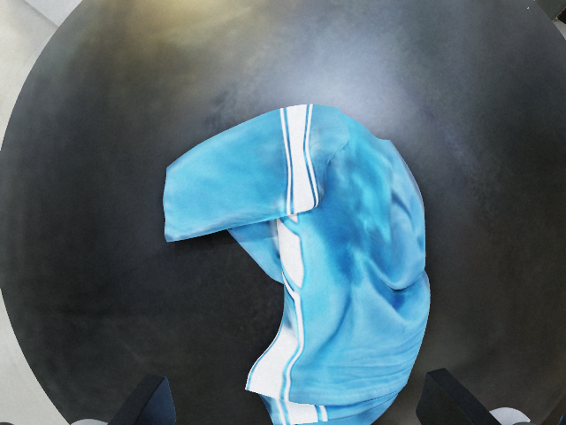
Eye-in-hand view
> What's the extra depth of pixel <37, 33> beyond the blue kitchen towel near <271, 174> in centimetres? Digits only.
63.9
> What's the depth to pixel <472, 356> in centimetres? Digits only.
19.2
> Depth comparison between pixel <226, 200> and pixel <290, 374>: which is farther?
pixel <226, 200>
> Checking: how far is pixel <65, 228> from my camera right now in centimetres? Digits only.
26.4
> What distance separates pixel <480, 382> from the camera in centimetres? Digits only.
18.6
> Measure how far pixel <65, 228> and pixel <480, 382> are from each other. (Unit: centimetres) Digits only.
50.5
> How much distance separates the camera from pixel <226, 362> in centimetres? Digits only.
22.3
